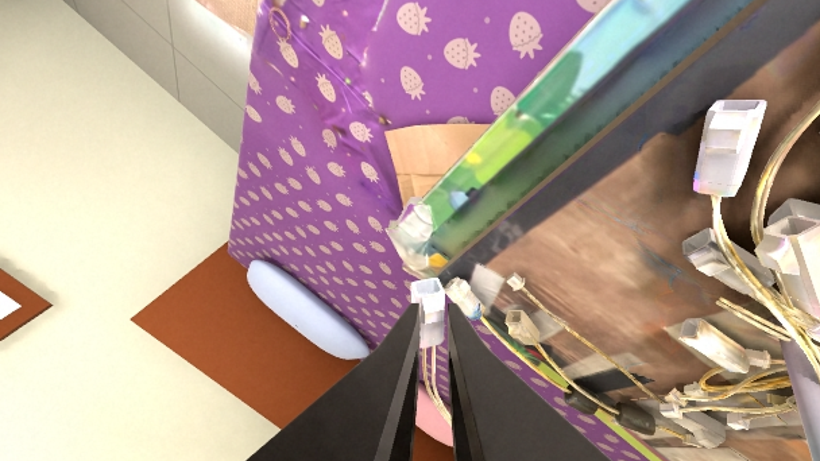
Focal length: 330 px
Which way should the end effector shift to line up with the wire at pixel (522, 329), left or right?
=> right
What's the depth to the wire at pixel (522, 329)? I need it in cm. Just the number.
=> 18.6
According to the camera on the gripper, do we move up or down to point at the wire at pixel (522, 329)?
=> down
